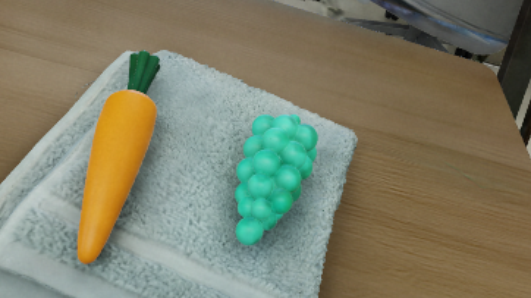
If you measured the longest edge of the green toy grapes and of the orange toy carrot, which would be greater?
orange toy carrot
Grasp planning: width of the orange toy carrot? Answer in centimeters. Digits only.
2.7
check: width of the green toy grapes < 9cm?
Yes.
